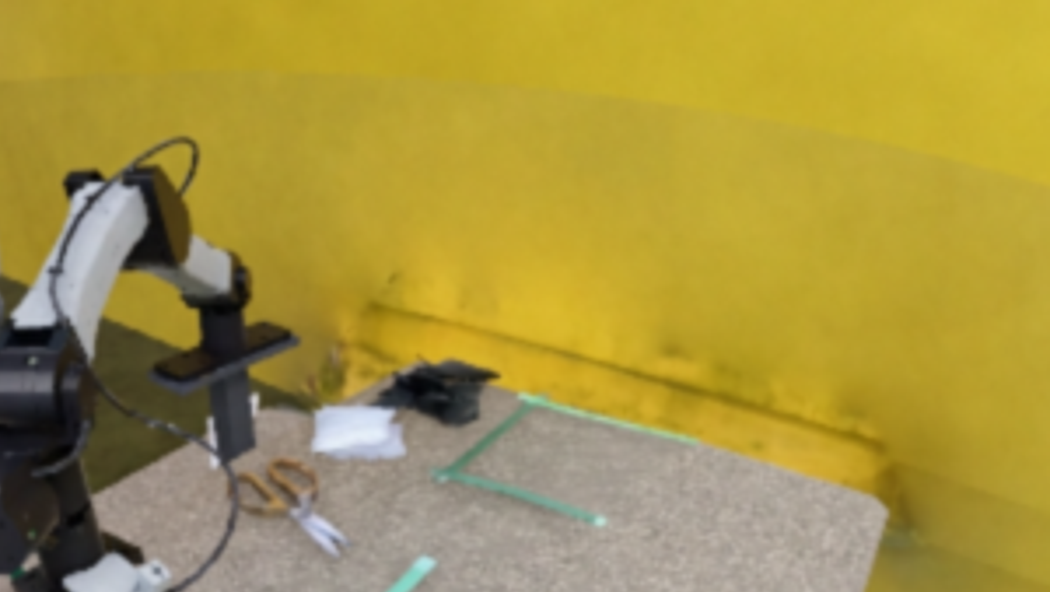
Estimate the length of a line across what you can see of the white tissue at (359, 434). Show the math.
Actual span ≈ 11.7 cm
Edges: (315, 434), (402, 434)
Span in the image = 402 - 315 = 87 px
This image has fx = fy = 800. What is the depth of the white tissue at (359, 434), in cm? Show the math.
Depth = focal length · actual span / span in the image = 800 · 11.7 / 87 = 107.6 cm
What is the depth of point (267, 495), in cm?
90.2
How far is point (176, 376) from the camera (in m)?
0.980
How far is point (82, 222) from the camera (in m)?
0.610
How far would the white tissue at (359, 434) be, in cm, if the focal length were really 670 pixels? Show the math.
Depth = focal length · actual span / span in the image = 670 · 11.7 / 87 = 90.1 cm
